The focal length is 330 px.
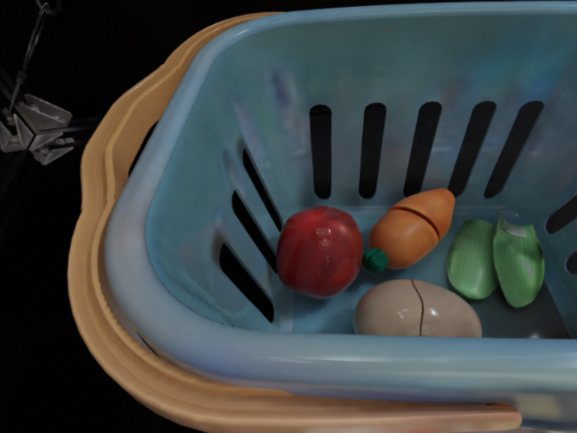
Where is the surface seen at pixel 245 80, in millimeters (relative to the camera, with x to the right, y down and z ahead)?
(-22, -72, 177)

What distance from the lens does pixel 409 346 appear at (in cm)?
6.2

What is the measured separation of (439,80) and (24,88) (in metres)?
0.344

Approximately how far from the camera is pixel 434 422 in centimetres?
6.3

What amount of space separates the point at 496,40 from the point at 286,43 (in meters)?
0.112

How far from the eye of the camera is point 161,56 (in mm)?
297

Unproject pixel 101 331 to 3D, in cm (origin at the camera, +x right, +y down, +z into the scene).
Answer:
(-4.5, 2.8, 8.3)

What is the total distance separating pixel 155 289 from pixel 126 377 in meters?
0.019

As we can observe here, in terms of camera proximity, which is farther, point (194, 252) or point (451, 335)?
point (451, 335)

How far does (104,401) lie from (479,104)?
38.9 centimetres

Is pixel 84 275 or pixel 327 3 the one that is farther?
pixel 327 3

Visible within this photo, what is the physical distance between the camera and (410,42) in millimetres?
175

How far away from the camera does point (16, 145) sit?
0.988ft

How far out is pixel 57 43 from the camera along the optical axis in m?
0.281

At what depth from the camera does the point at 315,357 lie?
2.48 inches

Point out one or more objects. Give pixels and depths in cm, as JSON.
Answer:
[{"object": "husk leaf", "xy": [515, 246], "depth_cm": 21.5}, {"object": "round red toy", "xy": [317, 244], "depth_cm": 17.1}, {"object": "toy carrot", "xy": [392, 239], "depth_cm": 19.1}]

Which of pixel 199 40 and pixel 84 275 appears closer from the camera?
pixel 84 275

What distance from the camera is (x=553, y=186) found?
21.0cm
